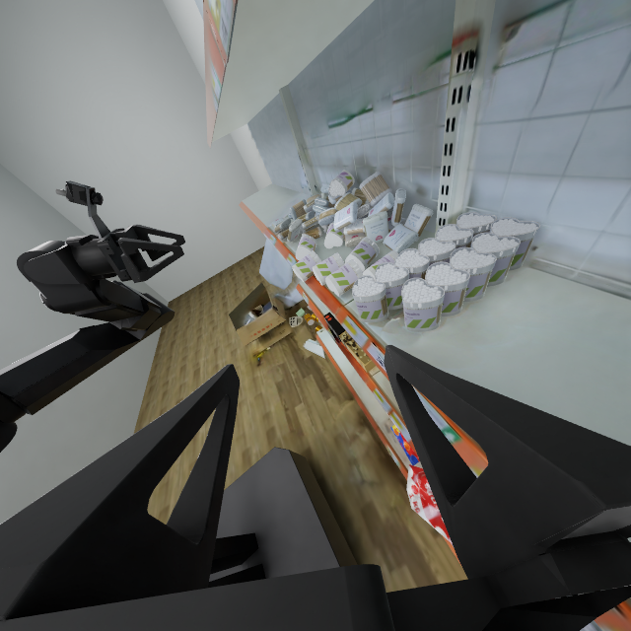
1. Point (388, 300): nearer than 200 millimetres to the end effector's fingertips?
No.
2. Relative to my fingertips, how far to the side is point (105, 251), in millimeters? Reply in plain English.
Roughly 293 millimetres left.
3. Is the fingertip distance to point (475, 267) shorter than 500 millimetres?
Yes.
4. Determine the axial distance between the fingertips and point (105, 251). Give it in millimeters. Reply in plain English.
Around 259 millimetres forward.
